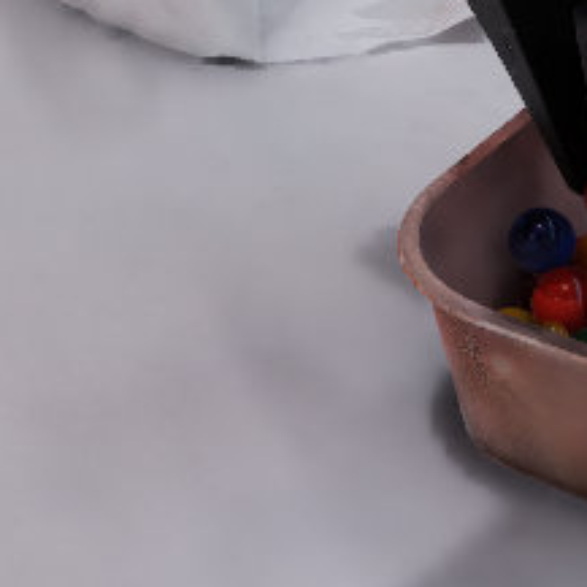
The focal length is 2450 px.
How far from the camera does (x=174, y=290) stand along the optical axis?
0.64 meters

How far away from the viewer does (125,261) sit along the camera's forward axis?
0.65 meters

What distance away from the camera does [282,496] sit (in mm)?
569

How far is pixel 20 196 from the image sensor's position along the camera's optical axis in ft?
2.24

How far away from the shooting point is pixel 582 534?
551mm

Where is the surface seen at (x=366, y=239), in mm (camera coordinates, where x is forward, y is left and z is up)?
(655, -19, 14)

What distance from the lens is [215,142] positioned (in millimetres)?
701

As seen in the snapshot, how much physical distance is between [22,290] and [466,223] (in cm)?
12.8

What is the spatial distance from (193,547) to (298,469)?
35mm

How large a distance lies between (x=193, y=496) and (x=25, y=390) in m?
0.06

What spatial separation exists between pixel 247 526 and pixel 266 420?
0.04 metres

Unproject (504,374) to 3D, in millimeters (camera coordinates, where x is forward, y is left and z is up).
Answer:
(546, -47, -18)

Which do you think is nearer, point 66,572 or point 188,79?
point 66,572

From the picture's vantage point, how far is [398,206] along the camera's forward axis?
26.25 inches

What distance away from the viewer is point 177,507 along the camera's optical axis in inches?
22.38
